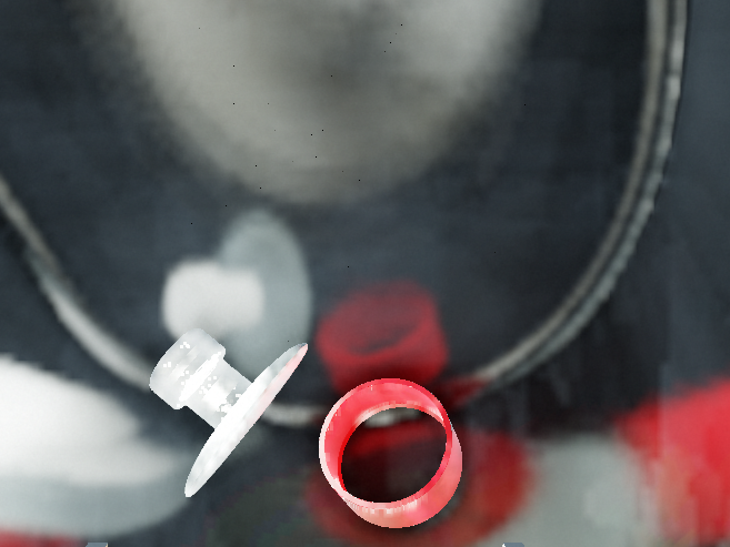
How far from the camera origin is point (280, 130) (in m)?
0.253

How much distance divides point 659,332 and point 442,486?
9.6cm

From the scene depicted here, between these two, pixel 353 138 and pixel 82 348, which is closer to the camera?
pixel 353 138

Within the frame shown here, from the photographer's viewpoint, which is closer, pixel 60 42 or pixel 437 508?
pixel 60 42

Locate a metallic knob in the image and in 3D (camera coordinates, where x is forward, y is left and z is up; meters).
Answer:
[188,364], at (0.286, 0.064, -0.033)

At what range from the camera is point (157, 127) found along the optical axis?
9.82 inches

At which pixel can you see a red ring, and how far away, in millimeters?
(339,436), 335 millimeters

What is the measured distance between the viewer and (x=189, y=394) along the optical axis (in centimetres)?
29.0

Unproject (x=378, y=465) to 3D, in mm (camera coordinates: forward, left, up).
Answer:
(336, -5, -79)

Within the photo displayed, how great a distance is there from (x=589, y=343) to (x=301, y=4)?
163 mm

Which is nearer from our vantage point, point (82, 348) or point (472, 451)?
point (82, 348)

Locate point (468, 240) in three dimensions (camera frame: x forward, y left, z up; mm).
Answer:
(288, -36, 12)

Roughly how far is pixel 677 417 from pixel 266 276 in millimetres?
144

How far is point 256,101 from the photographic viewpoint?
246 mm

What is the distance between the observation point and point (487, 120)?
255 millimetres

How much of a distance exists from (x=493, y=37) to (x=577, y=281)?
0.107 metres

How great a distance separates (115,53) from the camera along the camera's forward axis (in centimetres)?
23.2

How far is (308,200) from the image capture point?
0.272 metres

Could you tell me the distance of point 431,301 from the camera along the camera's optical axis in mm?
308
